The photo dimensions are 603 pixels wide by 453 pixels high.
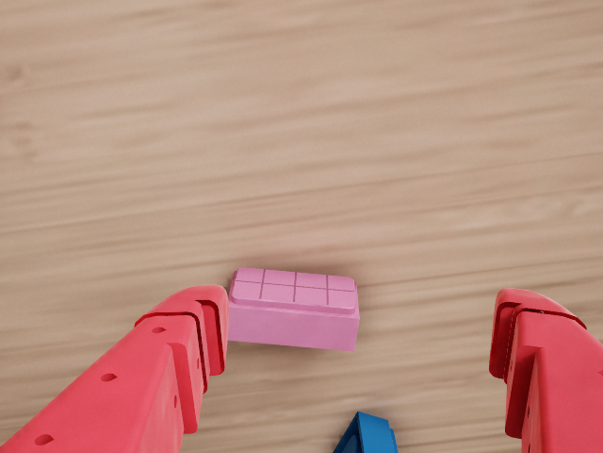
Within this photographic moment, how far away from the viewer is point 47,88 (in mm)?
137

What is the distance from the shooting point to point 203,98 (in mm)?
138

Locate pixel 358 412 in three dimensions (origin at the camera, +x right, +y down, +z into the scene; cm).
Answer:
(1.6, 5.3, 17.9)

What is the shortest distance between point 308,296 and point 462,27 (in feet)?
0.223

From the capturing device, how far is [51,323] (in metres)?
0.165

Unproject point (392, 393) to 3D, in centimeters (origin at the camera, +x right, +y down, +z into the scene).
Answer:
(2.6, 4.7, 17.7)

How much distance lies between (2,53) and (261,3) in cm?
5.6

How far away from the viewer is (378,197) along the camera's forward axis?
15.0 centimetres

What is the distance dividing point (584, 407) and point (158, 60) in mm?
107

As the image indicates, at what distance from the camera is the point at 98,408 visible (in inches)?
2.49

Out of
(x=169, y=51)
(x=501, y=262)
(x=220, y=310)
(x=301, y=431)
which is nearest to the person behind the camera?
(x=220, y=310)

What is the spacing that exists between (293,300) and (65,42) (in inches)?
2.93

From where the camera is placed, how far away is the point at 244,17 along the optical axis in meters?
0.131

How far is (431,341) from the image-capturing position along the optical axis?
0.169 meters

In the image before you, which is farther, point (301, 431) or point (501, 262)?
point (301, 431)

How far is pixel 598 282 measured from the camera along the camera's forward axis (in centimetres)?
16.1

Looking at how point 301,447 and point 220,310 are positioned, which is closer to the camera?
point 220,310
